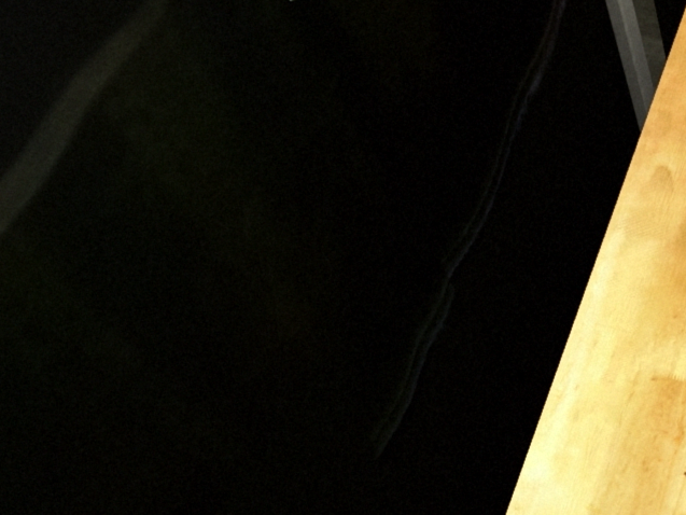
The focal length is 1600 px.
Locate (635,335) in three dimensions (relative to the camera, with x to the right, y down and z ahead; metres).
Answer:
(0.286, 0.076, 1.557)

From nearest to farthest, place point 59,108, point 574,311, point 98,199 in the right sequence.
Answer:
point 59,108, point 98,199, point 574,311

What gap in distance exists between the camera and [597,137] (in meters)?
2.267

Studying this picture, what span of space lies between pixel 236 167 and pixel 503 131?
624 millimetres

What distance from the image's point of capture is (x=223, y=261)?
138.7 cm

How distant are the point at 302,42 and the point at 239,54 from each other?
0.089 meters

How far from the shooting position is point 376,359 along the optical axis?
169.5 centimetres

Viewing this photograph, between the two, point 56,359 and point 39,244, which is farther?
point 56,359

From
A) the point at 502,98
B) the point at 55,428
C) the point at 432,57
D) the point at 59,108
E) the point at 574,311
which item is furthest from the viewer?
the point at 574,311

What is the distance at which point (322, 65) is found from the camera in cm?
142.0

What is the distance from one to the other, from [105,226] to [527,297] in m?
0.955

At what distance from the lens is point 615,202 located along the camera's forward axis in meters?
2.422

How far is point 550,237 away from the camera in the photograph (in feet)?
7.025

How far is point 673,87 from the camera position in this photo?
1.678 m

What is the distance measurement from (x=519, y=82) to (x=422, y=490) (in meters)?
0.506

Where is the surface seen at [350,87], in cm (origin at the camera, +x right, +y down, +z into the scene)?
(0.7, -16.4, 154.8)

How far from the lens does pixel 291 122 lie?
141.1cm

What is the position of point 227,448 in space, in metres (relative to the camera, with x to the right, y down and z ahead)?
(-0.108, 0.180, 1.504)

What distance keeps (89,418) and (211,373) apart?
0.143 meters

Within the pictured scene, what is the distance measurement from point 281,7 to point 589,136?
0.970m

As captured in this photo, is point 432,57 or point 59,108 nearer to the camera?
point 59,108

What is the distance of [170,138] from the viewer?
1256 millimetres
